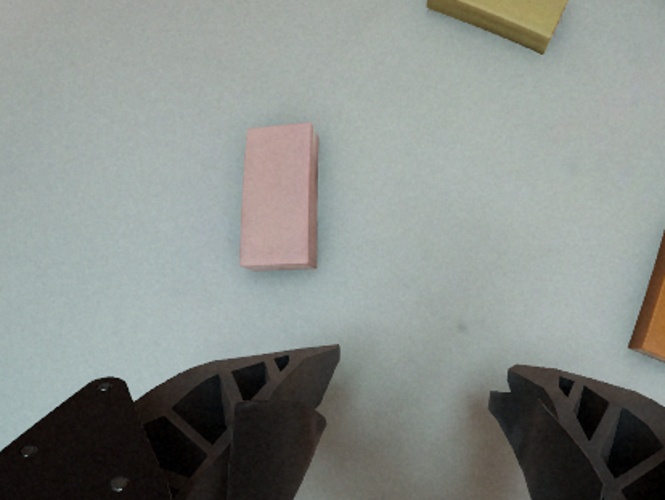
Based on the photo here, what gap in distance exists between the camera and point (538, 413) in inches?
3.16

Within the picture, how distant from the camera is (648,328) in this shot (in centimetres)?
14.5

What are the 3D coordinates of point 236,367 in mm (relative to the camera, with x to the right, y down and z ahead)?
(-20, 24, 96)

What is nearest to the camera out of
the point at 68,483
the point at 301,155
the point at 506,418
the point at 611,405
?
the point at 68,483

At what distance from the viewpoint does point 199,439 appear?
6.9 centimetres

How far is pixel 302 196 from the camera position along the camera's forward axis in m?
0.180

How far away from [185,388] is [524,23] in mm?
185

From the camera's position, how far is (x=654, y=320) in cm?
14.5

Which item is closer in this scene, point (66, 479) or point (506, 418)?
point (66, 479)

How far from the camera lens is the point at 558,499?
64mm

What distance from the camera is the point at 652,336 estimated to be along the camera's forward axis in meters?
0.144

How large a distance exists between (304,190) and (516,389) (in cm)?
10.9

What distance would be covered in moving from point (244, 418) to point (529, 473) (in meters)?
0.056

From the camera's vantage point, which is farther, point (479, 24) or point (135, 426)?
point (479, 24)

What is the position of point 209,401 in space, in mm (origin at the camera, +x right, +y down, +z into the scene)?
(-25, 29, 89)

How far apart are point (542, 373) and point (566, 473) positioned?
0.132 feet

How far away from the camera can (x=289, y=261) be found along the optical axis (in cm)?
17.6
